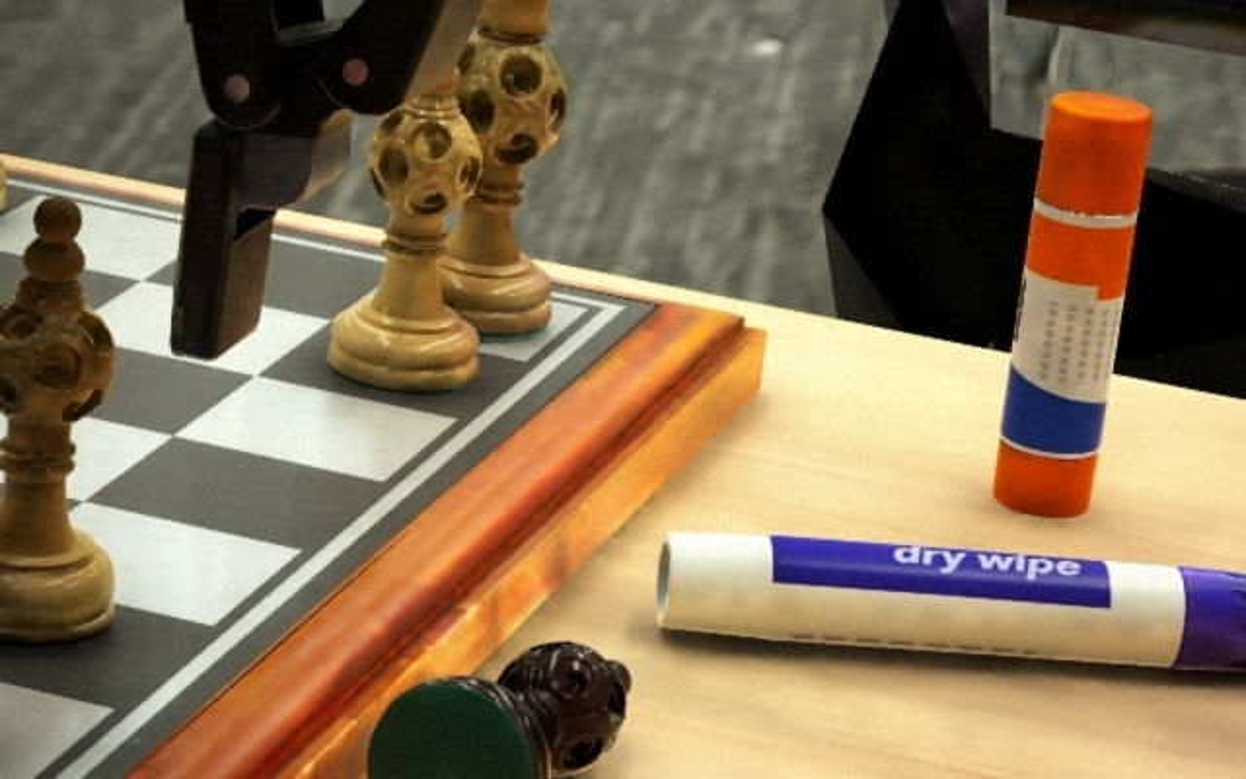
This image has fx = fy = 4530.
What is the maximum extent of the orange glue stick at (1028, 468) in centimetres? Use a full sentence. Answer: The longest side of the orange glue stick at (1028, 468) is approximately 6.1cm.
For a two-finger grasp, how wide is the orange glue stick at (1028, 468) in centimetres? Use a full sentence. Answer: In reality, the orange glue stick at (1028, 468) is 2.0cm wide.
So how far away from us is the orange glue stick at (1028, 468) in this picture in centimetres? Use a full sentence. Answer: In this image, the depth of the orange glue stick at (1028, 468) is roughly 87.2cm.
